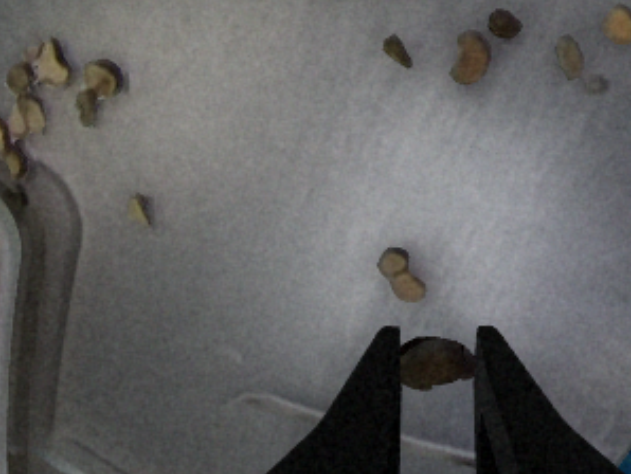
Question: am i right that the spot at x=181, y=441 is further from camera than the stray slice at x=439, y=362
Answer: Yes.

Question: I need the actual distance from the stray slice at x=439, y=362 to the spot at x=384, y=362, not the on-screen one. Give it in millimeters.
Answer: 20

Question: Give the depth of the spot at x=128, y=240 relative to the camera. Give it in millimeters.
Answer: 254

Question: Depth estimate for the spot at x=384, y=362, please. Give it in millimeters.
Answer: 91

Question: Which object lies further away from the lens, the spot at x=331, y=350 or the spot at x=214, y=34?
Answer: spot at x=331, y=350

